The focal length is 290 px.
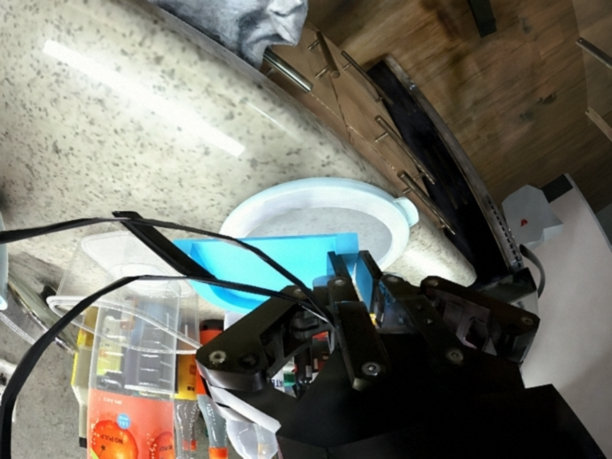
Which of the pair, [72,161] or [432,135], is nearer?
[72,161]

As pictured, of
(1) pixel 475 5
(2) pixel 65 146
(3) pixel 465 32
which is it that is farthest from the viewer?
(3) pixel 465 32

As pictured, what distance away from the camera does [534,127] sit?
3.769 ft

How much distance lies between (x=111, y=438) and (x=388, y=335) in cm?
27.0

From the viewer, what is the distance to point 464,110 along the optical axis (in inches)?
42.99

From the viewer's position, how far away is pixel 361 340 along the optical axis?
3.16 inches

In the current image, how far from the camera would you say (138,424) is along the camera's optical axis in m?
0.184

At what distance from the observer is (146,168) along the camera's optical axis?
7.24 inches

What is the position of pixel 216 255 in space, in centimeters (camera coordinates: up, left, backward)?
(-1.6, 5.5, -16.9)

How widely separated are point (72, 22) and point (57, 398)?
2.008 ft

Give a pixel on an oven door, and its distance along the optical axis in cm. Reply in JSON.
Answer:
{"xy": [508, 245], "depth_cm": 42.2}

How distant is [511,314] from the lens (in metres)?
0.090

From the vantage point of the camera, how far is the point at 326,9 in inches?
29.36

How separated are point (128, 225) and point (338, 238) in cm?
11.2

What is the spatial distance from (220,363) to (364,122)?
44.8 centimetres

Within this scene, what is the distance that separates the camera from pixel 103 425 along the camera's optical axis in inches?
6.90

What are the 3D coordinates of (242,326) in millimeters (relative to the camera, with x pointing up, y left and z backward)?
(-34, 22, -95)

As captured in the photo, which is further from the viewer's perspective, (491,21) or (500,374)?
(491,21)
